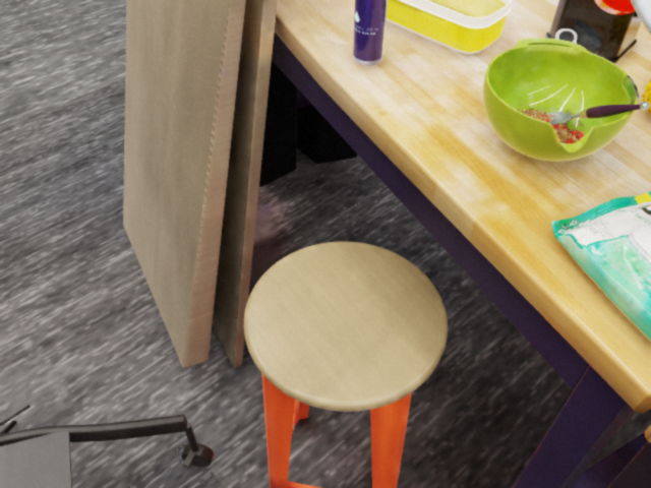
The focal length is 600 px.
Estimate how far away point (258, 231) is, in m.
2.065
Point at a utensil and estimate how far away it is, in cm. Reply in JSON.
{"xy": [596, 112], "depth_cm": 75.1}
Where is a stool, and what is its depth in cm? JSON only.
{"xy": [324, 353], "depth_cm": 94.9}
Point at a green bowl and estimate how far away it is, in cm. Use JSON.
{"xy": [566, 74], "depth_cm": 83.9}
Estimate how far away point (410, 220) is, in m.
2.104
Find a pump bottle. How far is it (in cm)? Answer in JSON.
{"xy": [366, 49], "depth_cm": 92.3}
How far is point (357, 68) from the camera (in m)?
0.945
